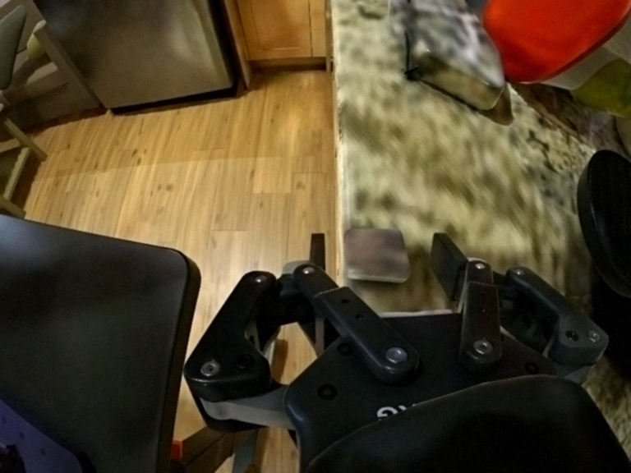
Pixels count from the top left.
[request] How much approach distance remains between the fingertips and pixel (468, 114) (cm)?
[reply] 9.7
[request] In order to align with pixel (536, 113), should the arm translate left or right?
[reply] right
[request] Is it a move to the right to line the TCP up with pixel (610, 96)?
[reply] Yep
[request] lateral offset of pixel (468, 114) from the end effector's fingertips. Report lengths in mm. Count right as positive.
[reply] 92
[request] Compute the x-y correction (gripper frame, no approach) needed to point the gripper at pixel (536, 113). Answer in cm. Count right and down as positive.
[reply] [17.6, -9.0]
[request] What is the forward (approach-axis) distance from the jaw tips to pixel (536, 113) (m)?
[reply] 0.108
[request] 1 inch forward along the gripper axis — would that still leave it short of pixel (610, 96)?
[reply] Yep
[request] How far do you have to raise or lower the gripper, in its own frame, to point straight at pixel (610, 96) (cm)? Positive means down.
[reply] -12.3
